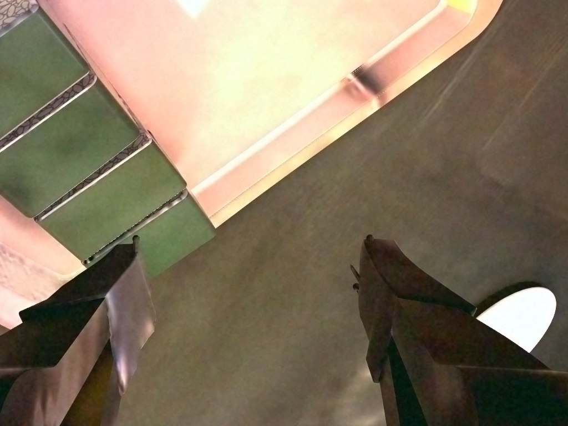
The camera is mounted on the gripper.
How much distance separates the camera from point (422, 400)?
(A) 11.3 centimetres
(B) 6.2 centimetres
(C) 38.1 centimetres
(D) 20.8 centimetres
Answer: A
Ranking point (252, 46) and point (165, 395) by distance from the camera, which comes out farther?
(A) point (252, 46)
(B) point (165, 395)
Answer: B
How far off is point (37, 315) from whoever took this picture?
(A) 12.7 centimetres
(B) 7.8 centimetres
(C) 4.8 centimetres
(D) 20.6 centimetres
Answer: A
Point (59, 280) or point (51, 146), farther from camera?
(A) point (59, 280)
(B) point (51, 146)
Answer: A
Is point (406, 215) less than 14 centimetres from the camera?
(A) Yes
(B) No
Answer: B
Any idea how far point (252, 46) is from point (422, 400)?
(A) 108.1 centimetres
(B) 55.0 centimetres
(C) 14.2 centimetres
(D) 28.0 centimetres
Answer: C
